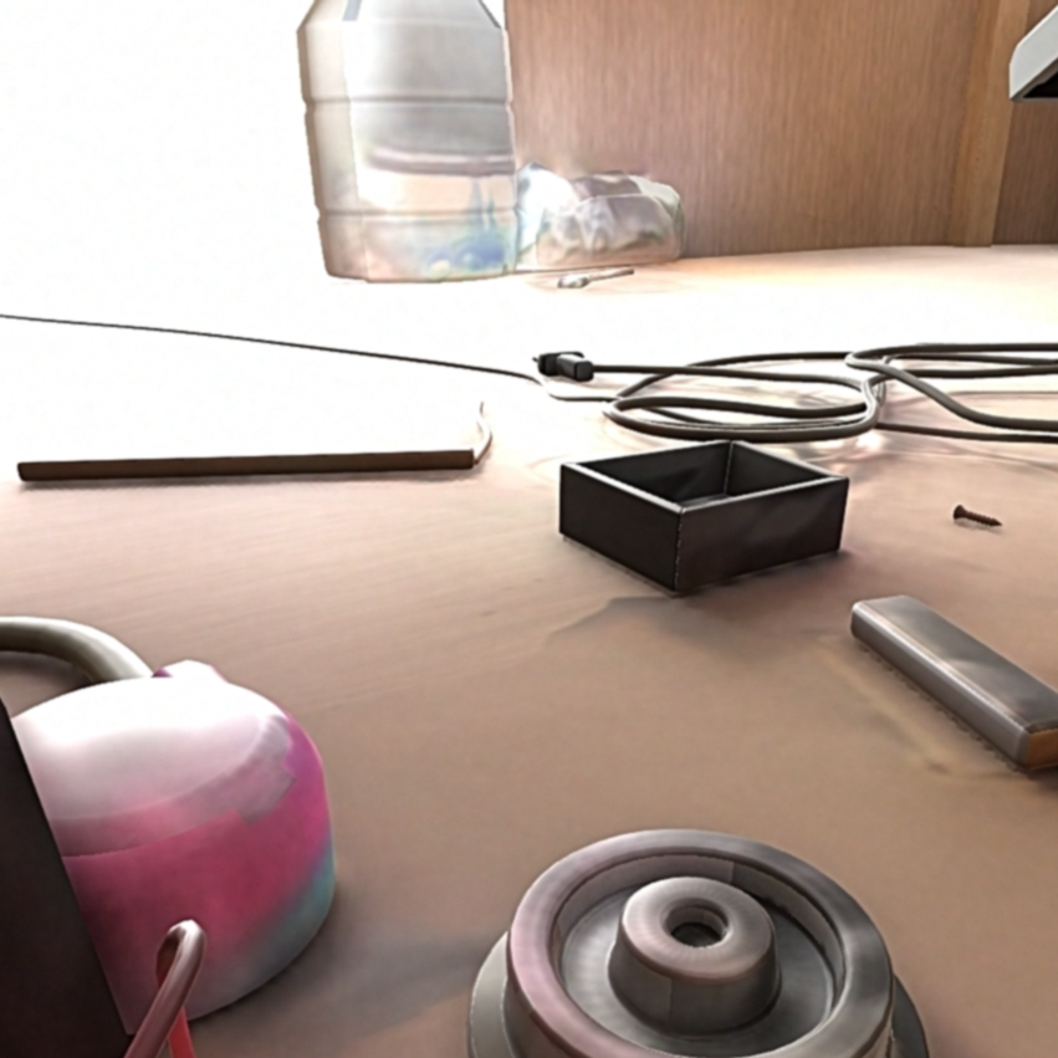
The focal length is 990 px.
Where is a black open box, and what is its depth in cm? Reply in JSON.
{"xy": [648, 509], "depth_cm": 32.3}
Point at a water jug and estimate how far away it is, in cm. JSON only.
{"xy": [440, 75], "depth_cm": 109.8}
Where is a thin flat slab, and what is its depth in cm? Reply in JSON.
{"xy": [225, 466], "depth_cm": 45.5}
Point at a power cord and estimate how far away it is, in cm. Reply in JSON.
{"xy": [556, 364], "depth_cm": 66.8}
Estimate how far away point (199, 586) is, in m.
0.34
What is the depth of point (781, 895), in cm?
14.7
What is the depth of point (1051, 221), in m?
1.73
